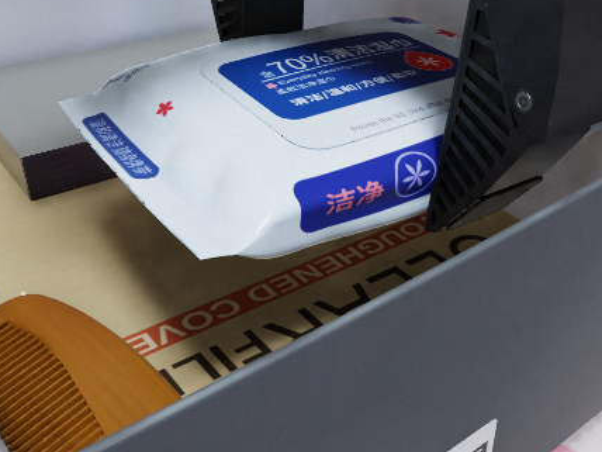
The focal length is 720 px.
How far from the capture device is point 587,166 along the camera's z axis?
0.29m

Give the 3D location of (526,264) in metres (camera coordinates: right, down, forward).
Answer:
(0.049, 0.008, 0.153)

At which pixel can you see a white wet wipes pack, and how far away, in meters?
[376, 107], 0.207 meters

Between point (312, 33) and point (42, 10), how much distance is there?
17.6 centimetres

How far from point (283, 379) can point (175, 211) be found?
0.223ft

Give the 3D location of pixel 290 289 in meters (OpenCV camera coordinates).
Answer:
(-0.004, 0.022, 0.251)

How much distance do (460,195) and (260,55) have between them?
0.282 feet

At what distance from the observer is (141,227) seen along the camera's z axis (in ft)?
0.93

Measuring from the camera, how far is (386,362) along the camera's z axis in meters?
0.14

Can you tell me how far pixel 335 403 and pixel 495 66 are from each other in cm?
8.7

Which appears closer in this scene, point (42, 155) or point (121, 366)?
point (121, 366)

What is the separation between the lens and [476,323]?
15.2 cm

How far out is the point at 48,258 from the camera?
26.7 centimetres

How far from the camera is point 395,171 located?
185 mm

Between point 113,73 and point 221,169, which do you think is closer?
point 221,169

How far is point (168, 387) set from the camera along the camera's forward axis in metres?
0.20

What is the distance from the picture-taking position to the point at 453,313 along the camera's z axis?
0.475 ft
